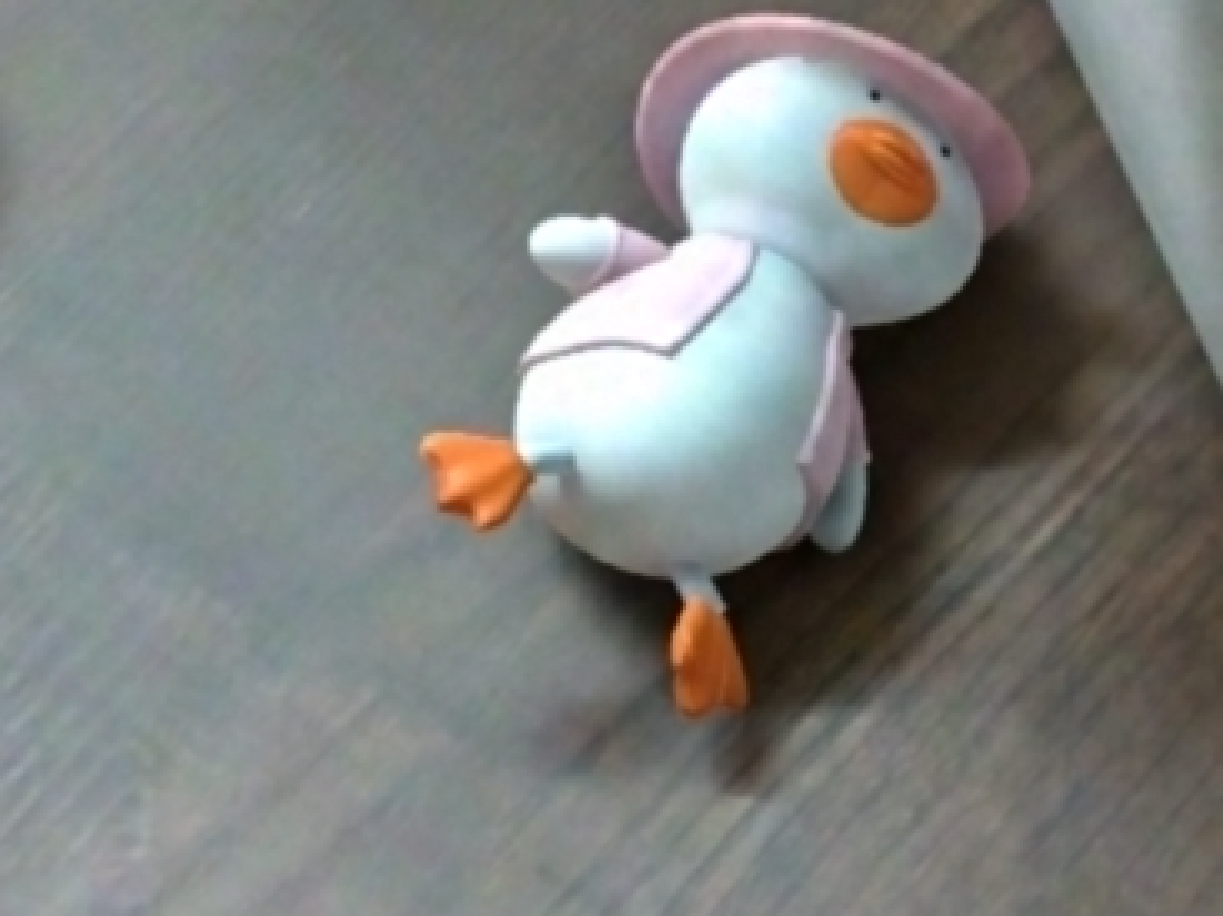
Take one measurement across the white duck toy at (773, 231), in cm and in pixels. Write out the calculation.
Physical size ≈ 9.9 cm
Edges: (602, 559), (876, 36)
Apparent size = sqrt((876 - 602)^2 + (559 - 36)^2) = 590 px
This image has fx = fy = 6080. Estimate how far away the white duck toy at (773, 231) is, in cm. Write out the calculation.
Distance = focal length * physical size / apparent size = 6080 * 9.9 / 590 = 102.0 cm
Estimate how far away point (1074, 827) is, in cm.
98.9
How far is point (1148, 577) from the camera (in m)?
1.016
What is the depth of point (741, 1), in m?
1.088
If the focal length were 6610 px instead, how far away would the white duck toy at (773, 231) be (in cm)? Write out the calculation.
Distance = focal length * physical size / apparent size = 6610 * 9.9 / 590 = 110.9 cm
